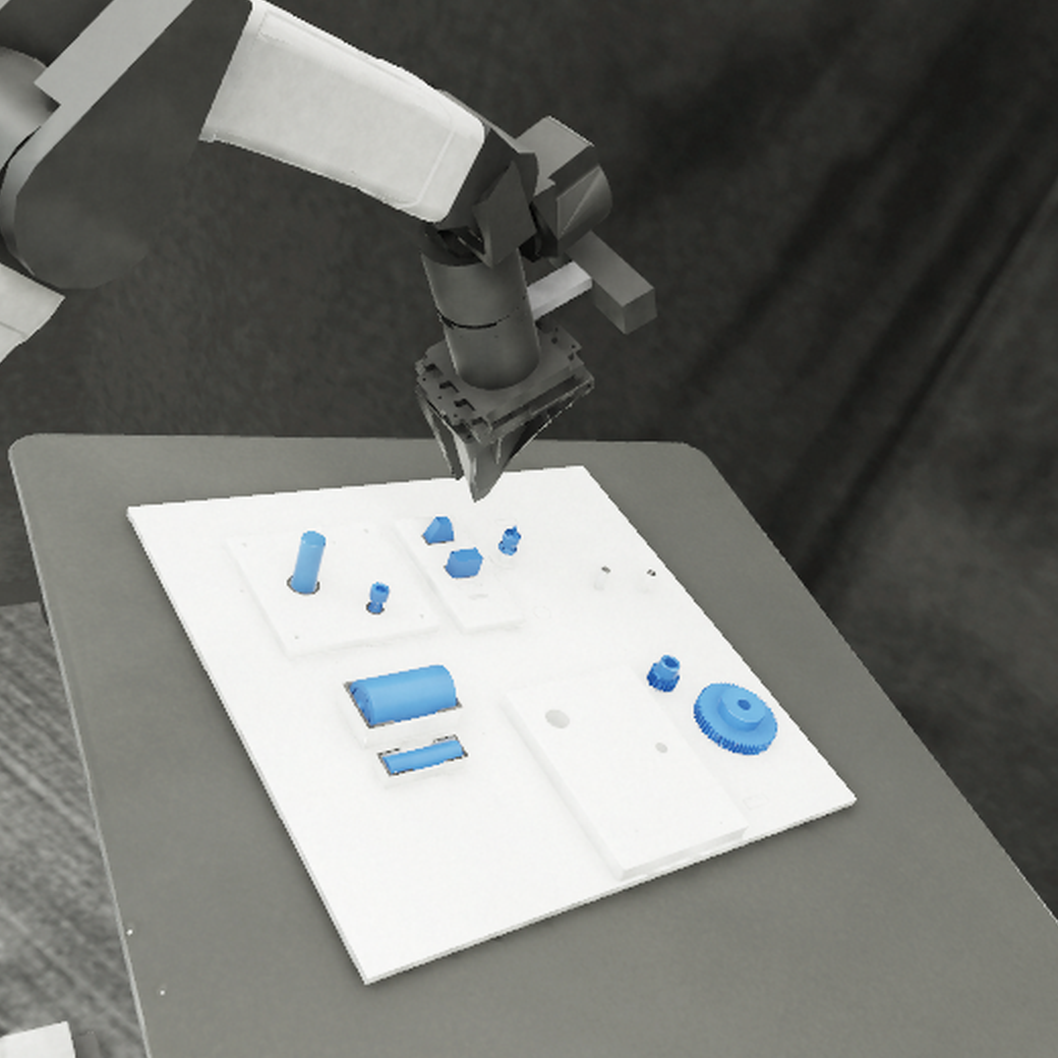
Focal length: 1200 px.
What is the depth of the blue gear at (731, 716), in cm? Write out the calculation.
Actual span ≈ 6.1 cm
Endpoints: (697, 697), (773, 740)
Span in pixels = √((773 - 697)² + (740 - 697)²) = 87 px
Distance from the camera = focal length · actual span / span in pixels = 1200 · 6.1 / 87 = 84.1 cm
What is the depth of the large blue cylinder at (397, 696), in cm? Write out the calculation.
Actual span ≈ 6.1 cm
Endpoints: (358, 705), (455, 685)
Span in pixels = √((455 - 358)² + (705 - 685)²) = 99 px
Distance from the camera = focal length · actual span / span in pixels = 1200 · 6.1 / 99 = 73.9 cm
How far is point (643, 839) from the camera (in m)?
0.740
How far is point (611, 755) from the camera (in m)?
0.783
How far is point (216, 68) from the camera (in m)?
0.441
